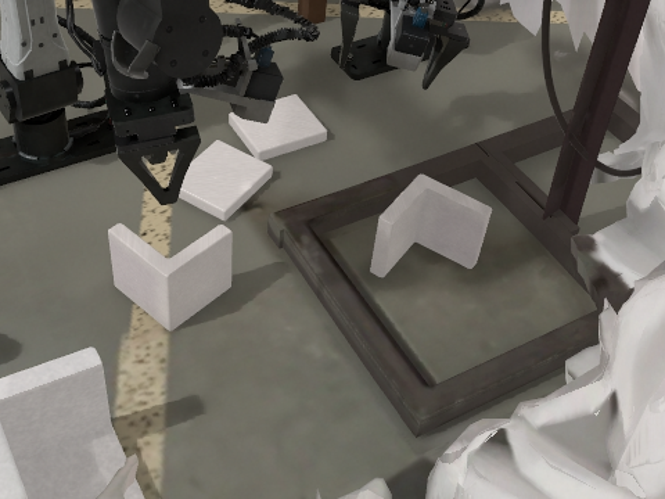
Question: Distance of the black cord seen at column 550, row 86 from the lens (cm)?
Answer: 97.3cm.

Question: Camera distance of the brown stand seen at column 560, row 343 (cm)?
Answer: 99.2cm.

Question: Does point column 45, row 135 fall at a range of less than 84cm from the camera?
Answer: No.

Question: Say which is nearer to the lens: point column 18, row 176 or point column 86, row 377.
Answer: Point column 86, row 377.

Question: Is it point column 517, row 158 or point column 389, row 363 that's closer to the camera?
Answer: Point column 389, row 363.

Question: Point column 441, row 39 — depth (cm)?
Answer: 109.0cm.

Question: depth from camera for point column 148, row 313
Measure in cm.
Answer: 100.9cm.

